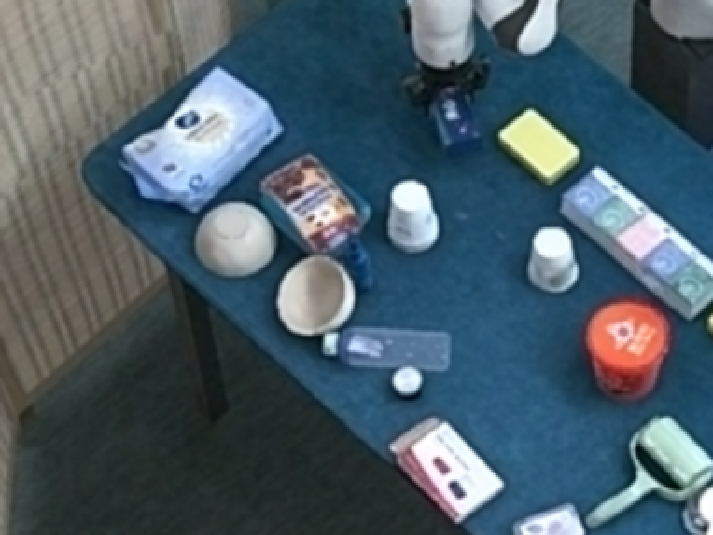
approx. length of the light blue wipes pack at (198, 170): 0.24 m
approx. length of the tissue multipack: 0.28 m
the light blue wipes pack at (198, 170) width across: 0.13 m
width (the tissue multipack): 0.09 m
